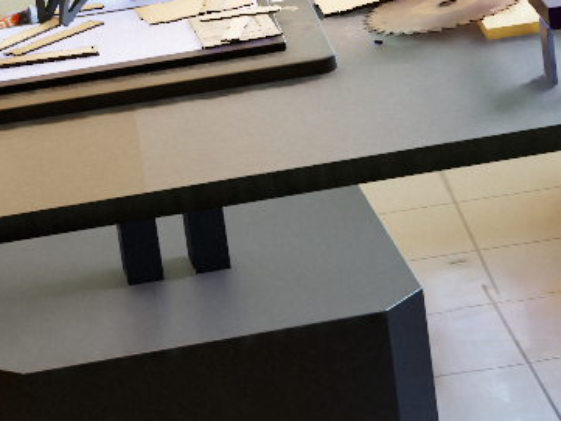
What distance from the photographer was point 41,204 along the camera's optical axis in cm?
291.5

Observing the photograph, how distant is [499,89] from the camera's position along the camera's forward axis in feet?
10.10

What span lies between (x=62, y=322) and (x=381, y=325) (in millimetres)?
438

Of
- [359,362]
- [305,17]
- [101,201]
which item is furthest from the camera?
[359,362]

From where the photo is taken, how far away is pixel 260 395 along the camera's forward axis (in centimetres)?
399.3

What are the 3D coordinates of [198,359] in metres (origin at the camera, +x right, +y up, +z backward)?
(-0.107, -0.194, -3.964)

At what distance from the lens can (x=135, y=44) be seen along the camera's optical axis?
3308 mm

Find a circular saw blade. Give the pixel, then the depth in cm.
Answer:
(423,14), 335.4 cm

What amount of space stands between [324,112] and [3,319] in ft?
3.81

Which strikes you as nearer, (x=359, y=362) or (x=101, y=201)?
(x=101, y=201)

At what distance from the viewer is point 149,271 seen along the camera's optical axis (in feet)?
13.77

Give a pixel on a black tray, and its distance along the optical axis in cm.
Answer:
(302,45), 325.8 cm

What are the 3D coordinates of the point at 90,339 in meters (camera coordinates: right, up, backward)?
(-0.251, -0.171, -4.019)

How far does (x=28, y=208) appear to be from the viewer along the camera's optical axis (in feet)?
9.53

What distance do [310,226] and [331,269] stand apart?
19.4cm

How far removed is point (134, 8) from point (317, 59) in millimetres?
340

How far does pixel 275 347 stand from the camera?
13.044 ft

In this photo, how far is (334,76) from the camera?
319.8 centimetres
